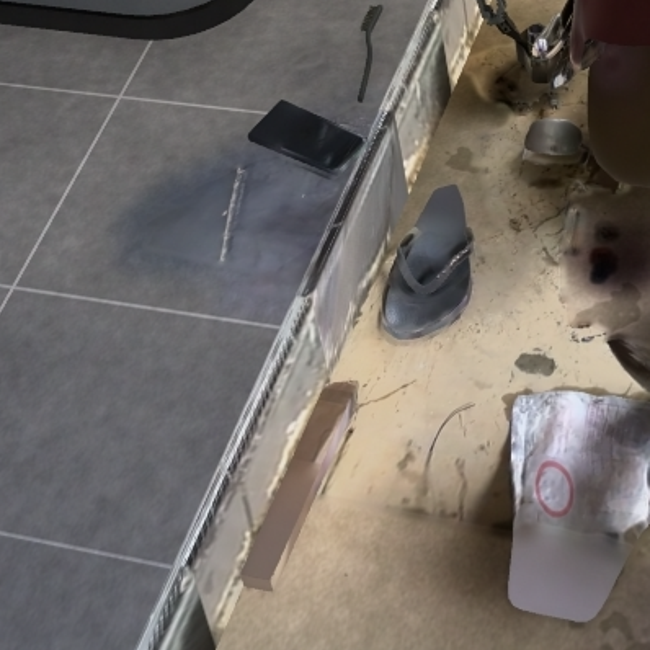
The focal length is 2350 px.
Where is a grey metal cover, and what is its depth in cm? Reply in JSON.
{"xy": [549, 134], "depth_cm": 344.4}
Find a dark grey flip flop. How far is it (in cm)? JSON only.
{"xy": [441, 280], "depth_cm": 328.0}
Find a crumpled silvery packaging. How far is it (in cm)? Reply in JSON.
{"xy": [574, 500], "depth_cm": 298.0}
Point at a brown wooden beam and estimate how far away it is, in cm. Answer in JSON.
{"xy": [338, 412], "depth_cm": 315.3}
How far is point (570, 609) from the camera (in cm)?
286.1
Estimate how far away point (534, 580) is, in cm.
290.3
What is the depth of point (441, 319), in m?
3.253
